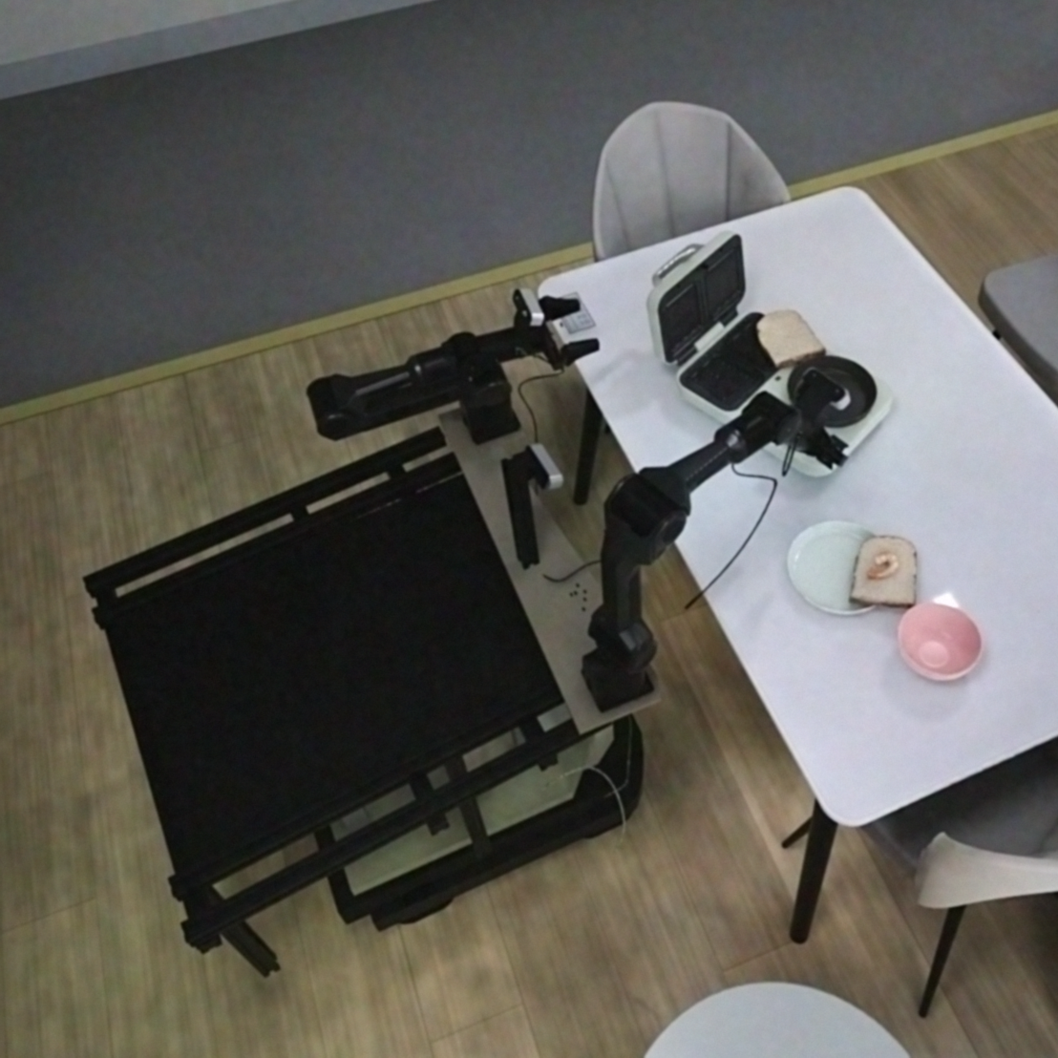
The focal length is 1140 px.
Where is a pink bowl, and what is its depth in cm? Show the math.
Position in the image: (927, 637)
Edge pixels: (908, 610), (968, 670)
Span in pixels = √((968 − 908)² + (670 − 610)²) = 85 px
Physical span ≈ 12.8 cm
Depth = focal length × physical span / span in pixels = 1140 × 12.8 / 85 = 171.7 cm
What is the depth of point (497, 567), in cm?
200.3
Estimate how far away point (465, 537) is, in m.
2.046
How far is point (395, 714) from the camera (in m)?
1.835
